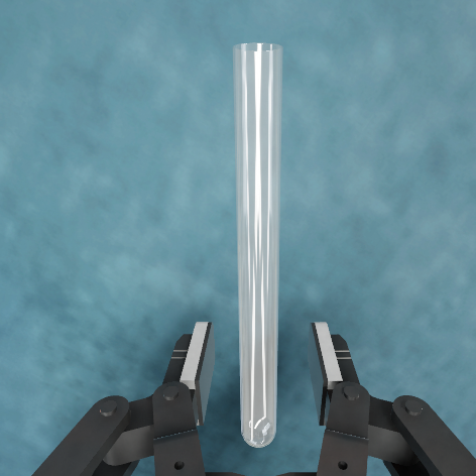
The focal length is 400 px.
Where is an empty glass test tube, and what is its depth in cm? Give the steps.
Pixel: (259, 399)
Endpoints: (258, 42), (258, 447)
Apparent span = 447 − 42 = 405 px
True span ≈ 19.2 cm
Depth = focal length × true span / apparent span = 400 × 19.2 / 405 = 19.0 cm
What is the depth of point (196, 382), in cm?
13.6
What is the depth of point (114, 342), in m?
0.215
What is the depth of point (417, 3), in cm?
16.0
